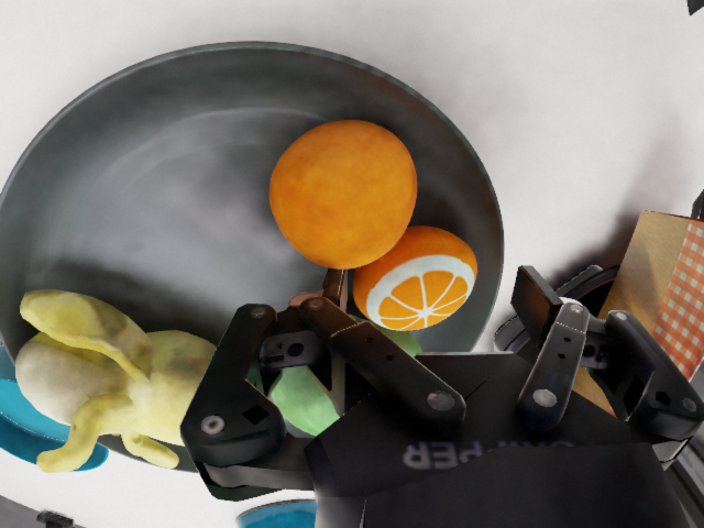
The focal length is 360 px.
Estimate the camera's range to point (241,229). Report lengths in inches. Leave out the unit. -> 6.0
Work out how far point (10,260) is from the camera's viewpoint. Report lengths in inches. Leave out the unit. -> 3.9
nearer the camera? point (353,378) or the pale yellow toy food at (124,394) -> point (353,378)
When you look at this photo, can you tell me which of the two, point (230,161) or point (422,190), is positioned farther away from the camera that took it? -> point (422,190)
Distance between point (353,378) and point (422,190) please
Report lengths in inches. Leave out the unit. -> 4.0
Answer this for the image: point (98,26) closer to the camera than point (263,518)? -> Yes.
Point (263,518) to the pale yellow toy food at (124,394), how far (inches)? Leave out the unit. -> 12.4
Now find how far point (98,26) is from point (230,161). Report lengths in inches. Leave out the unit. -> 3.1
